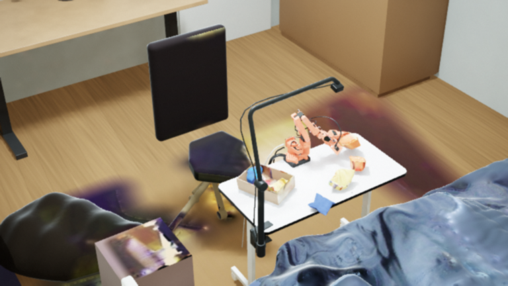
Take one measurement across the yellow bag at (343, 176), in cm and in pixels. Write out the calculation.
Actual span ≈ 11.0 cm
Endpoints: (334, 189), (348, 169)
Span in the image = √((348 − 334)² + (189 − 169)²) = 24 px
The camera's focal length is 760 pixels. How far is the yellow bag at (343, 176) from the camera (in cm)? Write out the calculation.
Depth = focal length × actual span / span in the image = 760 × 11.0 / 24 = 348.3 cm
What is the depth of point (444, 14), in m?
5.064
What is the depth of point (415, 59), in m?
5.118
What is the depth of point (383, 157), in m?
3.553
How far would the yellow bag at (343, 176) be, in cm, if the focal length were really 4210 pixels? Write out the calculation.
Depth = focal length × actual span / span in the image = 4210 × 11.0 / 24 = 1929.6 cm
